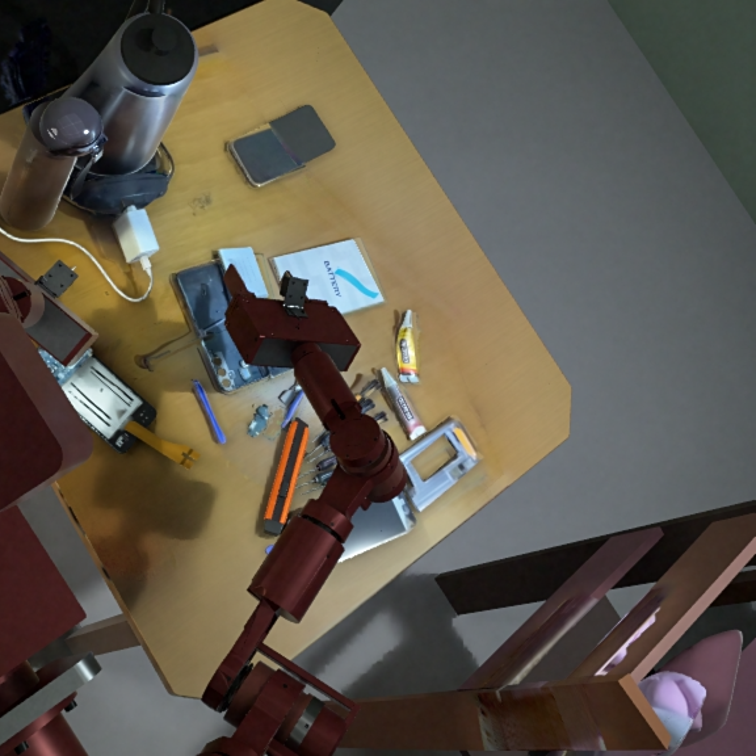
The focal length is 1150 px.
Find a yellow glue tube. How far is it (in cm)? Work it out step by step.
Location: (406, 362)
Opposite edges: (405, 326), (408, 382)
Span in pixels = √((408 − 405)² + (382 − 326)²) = 56 px
True span ≈ 7.9 cm
Depth = focal length × true span / span in pixels = 1150 × 7.9 / 56 = 162.2 cm
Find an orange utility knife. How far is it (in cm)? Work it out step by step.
Location: (294, 453)
Opposite edges: (270, 535), (302, 420)
Span in pixels = √((302 − 270)² + (535 − 420)²) = 119 px
True span ≈ 16.0 cm
Depth = focal length × true span / span in pixels = 1150 × 16.0 / 119 = 154.6 cm
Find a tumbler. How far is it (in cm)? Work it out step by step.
Location: (34, 197)
Opposite edges: (14, 157), (68, 178)
Span in pixels = √((68 − 14)² + (178 − 157)²) = 58 px
True span ≈ 6.5 cm
Depth = focal length × true span / span in pixels = 1150 × 6.5 / 58 = 128.9 cm
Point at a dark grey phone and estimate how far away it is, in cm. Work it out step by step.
Location: (297, 139)
Opposite edges: (269, 122), (292, 169)
Span in pixels = √((292 − 269)² + (169 − 122)²) = 52 px
True span ≈ 7.5 cm
Depth = focal length × true span / span in pixels = 1150 × 7.5 / 52 = 165.9 cm
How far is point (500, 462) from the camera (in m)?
1.618
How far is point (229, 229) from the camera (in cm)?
155.6
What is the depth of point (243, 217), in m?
1.569
